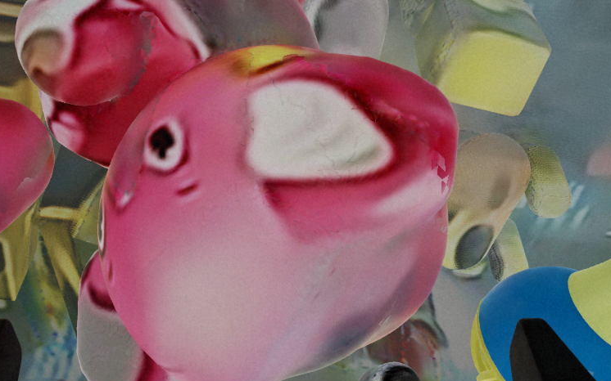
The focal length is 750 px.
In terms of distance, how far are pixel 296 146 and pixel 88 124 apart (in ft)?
0.23

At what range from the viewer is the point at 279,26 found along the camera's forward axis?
16.5cm

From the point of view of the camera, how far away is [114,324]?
154 mm

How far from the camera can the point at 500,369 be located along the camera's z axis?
0.876ft

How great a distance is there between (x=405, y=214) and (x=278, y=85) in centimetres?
3.1

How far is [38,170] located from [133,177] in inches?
0.70

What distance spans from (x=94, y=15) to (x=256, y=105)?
45 mm

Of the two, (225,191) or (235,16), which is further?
(235,16)

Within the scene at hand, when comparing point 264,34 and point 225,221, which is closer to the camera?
point 225,221

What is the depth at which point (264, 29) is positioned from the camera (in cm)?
16.2

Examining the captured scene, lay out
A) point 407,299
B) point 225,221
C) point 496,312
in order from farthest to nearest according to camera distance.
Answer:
point 496,312, point 407,299, point 225,221

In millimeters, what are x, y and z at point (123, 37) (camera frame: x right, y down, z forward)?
(-37, -31, 153)

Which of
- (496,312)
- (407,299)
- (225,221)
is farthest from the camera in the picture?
(496,312)

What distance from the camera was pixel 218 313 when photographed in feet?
0.40

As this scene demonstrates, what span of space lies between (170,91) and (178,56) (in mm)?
20

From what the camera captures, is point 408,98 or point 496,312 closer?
point 408,98

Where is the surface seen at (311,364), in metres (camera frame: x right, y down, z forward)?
(0.001, 0.032, 0.140)

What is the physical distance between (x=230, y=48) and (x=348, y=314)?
0.06 m

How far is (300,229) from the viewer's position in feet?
0.40

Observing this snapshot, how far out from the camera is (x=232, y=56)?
0.461ft

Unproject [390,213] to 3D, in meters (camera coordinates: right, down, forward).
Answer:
(0.014, 0.004, 0.121)

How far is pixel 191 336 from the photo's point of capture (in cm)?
12.7

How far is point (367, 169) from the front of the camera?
120 millimetres
